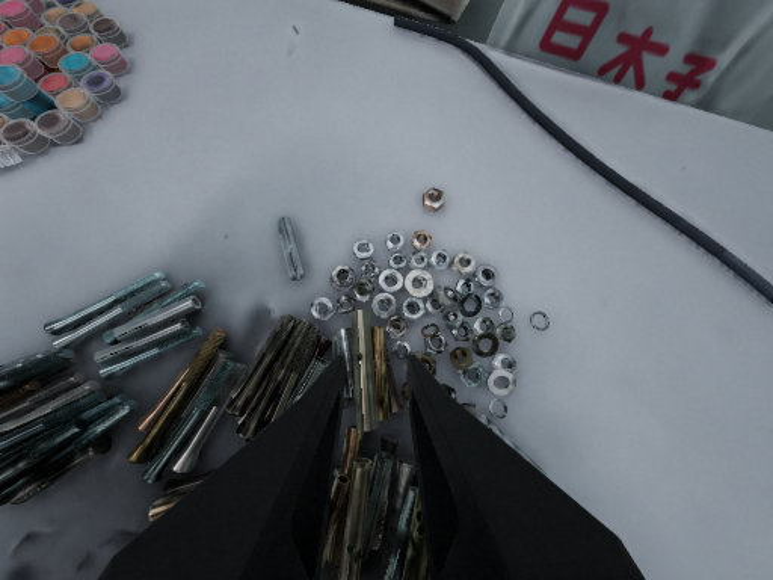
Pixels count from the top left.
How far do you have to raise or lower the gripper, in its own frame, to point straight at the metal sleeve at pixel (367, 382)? Down 0.027 m
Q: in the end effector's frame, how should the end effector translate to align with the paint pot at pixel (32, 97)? Left 0.259 m and up 0.122 m
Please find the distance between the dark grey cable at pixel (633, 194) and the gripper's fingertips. Around 0.248 m
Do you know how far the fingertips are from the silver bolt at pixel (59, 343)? Around 0.197 m
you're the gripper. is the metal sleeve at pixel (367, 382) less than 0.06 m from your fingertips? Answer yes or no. Yes
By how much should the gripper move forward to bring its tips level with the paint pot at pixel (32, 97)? Around 0.162 m
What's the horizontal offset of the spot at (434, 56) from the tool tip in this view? Right 0.061 m
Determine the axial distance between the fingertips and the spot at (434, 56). Around 0.240 m
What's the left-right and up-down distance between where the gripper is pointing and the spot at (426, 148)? Right 0.045 m and up 0.089 m
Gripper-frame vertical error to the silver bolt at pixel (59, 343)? Down 0.018 m
